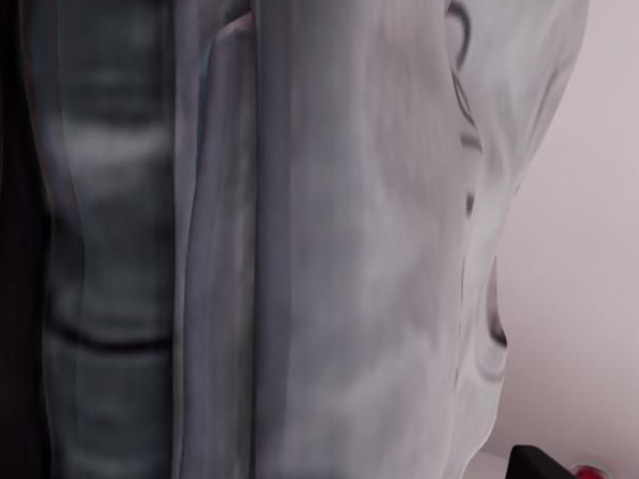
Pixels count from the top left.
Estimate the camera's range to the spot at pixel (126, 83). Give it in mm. Depth: 211 mm.
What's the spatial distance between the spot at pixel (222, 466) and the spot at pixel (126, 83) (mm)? 101 mm or so.
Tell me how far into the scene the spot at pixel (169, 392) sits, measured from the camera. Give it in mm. Somewhere near 240 mm.
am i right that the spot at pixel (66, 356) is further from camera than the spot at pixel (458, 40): no
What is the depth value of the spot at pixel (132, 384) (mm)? Roughly 233 mm.
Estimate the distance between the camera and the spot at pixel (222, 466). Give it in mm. The depth is 226 mm.
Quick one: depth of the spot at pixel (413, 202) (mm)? Around 200 mm.
